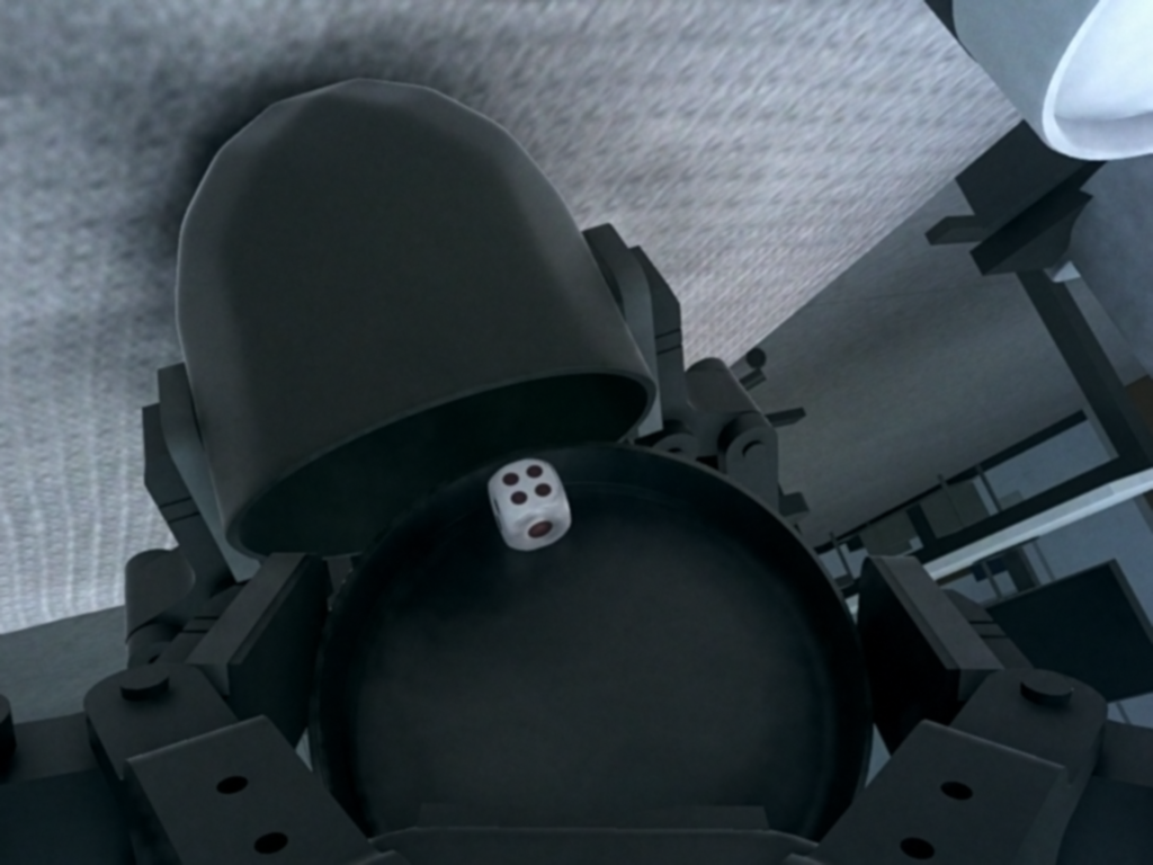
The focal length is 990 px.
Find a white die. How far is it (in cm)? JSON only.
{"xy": [520, 499], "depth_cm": 16.0}
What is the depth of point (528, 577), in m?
0.166
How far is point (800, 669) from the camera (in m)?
0.157
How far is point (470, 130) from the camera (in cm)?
16.1
